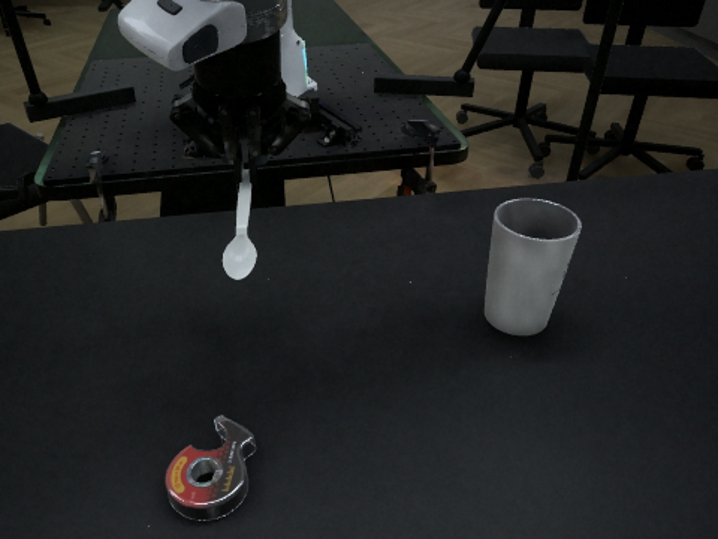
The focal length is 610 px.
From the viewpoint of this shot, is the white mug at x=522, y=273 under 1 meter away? yes
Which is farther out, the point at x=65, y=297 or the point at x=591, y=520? the point at x=65, y=297
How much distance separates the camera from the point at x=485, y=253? 0.807 meters
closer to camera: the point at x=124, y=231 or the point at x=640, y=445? the point at x=640, y=445
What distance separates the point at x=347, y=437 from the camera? 0.555 meters
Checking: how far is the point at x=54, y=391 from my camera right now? 0.587 meters
